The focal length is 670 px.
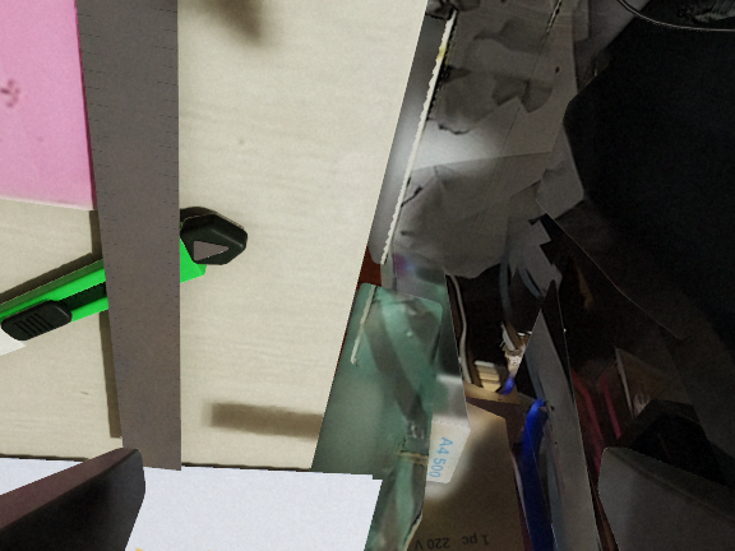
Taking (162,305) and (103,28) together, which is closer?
(103,28)

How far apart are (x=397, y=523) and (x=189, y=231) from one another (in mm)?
500

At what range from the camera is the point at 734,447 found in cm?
79.6

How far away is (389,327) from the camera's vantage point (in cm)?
78.4

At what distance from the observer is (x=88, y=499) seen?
104mm

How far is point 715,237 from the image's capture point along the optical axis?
2.620ft

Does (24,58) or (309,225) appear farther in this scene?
(309,225)

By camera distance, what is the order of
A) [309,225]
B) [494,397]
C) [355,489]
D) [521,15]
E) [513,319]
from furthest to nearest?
1. [494,397]
2. [513,319]
3. [521,15]
4. [355,489]
5. [309,225]

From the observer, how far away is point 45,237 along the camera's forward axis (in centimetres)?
23.1

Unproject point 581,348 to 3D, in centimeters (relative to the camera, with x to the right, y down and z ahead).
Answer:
(49.2, 16.9, 153.2)

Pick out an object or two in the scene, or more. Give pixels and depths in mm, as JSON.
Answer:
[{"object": "green craft knife", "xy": [47, 310], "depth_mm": 240}, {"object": "silver metal ruler", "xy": [146, 360], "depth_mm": 260}]

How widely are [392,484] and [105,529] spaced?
610mm

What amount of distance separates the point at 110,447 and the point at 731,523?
0.968 ft

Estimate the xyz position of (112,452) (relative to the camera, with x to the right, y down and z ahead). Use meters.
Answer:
(-0.046, 0.032, 0.121)

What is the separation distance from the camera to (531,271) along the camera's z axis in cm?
136.2

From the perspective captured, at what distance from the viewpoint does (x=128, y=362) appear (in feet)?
0.86

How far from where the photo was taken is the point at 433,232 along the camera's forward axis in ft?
3.58

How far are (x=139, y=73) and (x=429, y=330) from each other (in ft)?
1.99
